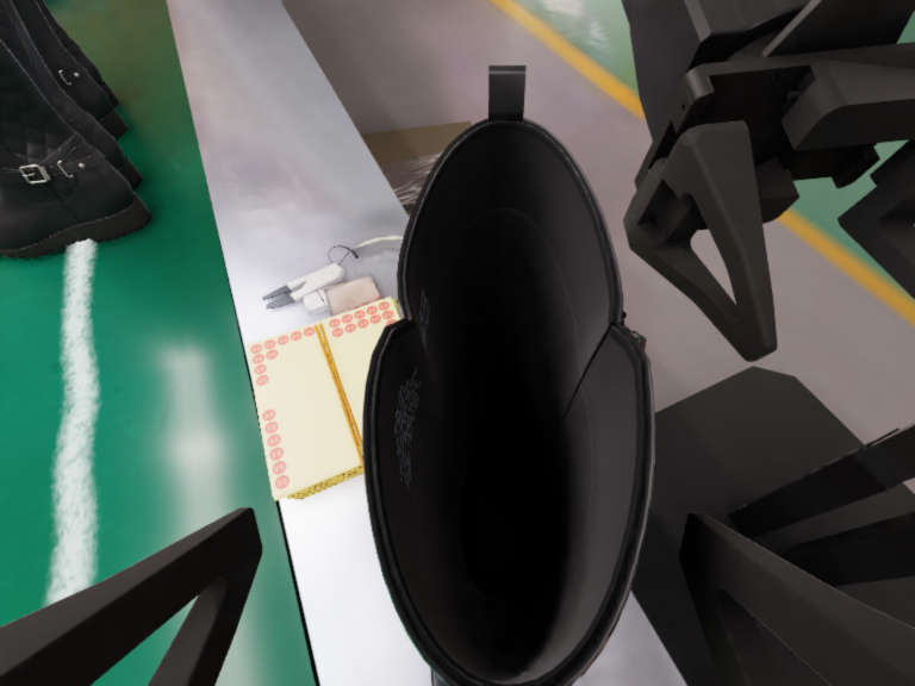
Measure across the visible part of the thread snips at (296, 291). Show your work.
True size ~ 10.1 cm
Edge pixels: (265, 307), (342, 268)
Size in the image = sqrt((342 - 265)**2 + (307 - 268)**2) = 86 px
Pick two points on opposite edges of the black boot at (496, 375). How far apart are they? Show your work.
True size ~ 5.8 cm
Edge pixels: (366, 375), (651, 375)
Size in the image = 651 - 366 = 285 px
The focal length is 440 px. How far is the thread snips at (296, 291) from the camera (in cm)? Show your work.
Distance from the camera = focal length * true size / size in the image = 440 * 10.1 / 86 = 51.7 cm
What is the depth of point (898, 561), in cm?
55.7
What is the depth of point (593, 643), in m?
0.068
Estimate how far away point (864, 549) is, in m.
0.598
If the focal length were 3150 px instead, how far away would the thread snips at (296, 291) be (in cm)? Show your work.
Distance from the camera = focal length * true size / size in the image = 3150 * 10.1 / 86 = 369.9 cm
